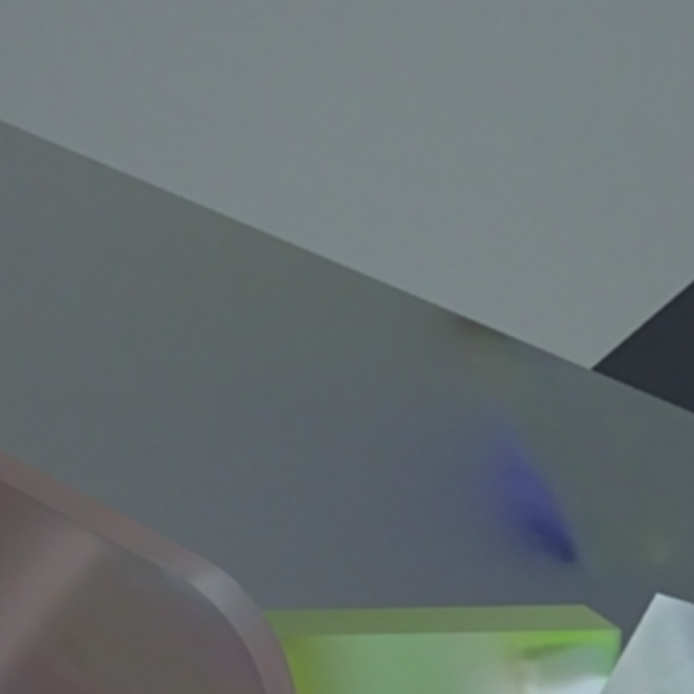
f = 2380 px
Input: Report the depth value at the spot at pixel (454, 627).
Output: Around 89.3 cm
Input: Tell me how far it is between the spot at pixel (540, 642) and the spot at pixel (487, 685).
Output: Around 2.8 cm
Input: How far off is the spot at pixel (540, 642) from whoever took this picture?
Output: Around 89.4 cm
Input: the depth at the spot at pixel (576, 627)?
Output: Around 89.4 cm
